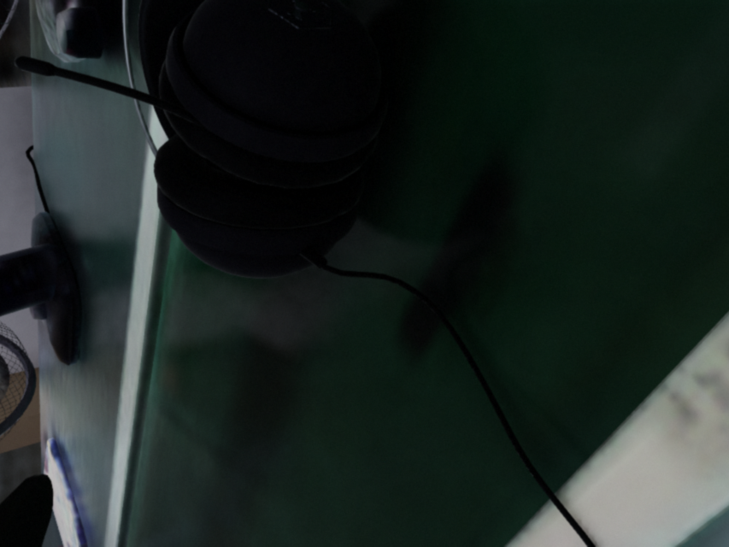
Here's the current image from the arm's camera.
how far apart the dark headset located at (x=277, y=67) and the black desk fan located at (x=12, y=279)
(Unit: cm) The Euclidean distance from the dark headset located at (x=277, y=67) to the black desk fan located at (x=12, y=279) measures 74.7 centimeters.
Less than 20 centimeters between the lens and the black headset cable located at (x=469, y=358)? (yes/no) No.
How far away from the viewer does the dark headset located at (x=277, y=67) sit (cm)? The distance between the lens and the dark headset located at (x=277, y=67) is 29.4 centimeters.
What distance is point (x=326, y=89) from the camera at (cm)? The distance from the camera to point (x=326, y=89) is 30.2 centimeters.
